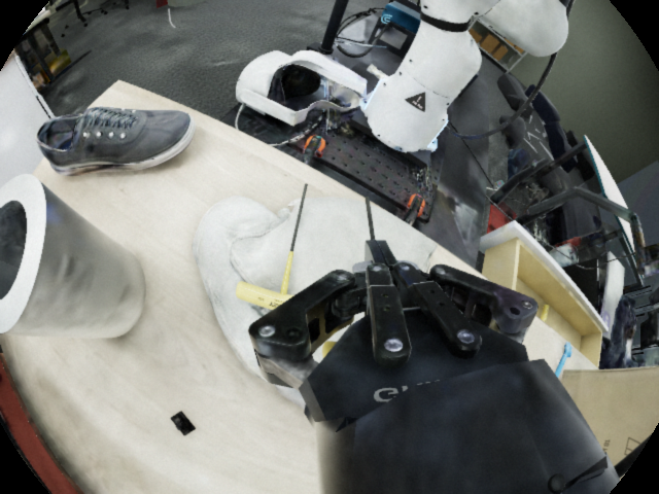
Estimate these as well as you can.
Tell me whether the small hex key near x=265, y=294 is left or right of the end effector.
The small hex key near x=265, y=294? left.
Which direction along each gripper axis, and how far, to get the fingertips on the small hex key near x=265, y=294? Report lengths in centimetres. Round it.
Move 8 centimetres to the left, 4 centimetres down and 1 centimetre forward.
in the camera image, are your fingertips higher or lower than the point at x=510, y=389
The fingertips are higher in the camera image.
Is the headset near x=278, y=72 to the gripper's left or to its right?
left
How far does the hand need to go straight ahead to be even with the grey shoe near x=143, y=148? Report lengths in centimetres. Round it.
9 centimetres ahead.
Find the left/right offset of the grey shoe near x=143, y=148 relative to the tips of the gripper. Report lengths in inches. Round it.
It comes to 9 inches to the left.
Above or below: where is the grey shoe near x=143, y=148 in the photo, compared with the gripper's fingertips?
In the photo, the grey shoe near x=143, y=148 is above the gripper's fingertips.
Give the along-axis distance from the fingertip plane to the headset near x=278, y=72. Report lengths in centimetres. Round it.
The headset near x=278, y=72 is 34 centimetres ahead.
